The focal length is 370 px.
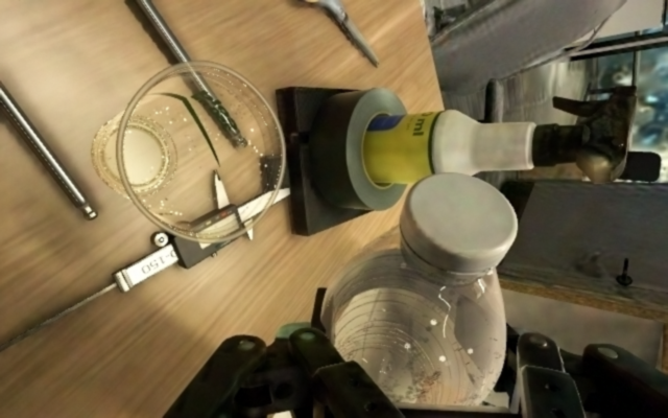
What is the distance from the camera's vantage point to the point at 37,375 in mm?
232

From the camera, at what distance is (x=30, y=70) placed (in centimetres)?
21.8

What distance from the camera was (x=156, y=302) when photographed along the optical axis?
286 millimetres

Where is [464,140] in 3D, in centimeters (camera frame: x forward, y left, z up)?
(30.6, -11.0, 5.7)

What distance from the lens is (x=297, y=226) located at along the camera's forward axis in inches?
14.93

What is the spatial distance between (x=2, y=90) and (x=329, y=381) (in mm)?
239

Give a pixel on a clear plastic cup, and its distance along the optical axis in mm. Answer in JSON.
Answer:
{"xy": [166, 159], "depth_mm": 281}

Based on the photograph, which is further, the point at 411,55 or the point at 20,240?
the point at 411,55

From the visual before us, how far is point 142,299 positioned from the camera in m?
0.278

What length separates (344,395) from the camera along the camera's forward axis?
0.272ft

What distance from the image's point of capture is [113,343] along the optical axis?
26.5 cm

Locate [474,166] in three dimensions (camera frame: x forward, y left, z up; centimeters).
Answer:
(31.3, -12.0, 3.6)

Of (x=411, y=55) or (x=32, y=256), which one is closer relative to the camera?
(x=32, y=256)

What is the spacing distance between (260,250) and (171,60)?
182 millimetres

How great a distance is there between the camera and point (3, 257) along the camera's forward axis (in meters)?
0.215

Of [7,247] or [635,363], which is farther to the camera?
[7,247]

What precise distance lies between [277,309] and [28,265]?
216 millimetres

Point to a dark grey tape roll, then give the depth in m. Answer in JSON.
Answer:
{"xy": [329, 160], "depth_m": 0.349}

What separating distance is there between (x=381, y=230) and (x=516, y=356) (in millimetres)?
408

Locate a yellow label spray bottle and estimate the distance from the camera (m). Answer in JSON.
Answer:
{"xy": [466, 138], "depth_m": 0.306}

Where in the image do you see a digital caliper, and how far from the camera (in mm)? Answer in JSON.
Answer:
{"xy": [146, 265], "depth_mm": 272}
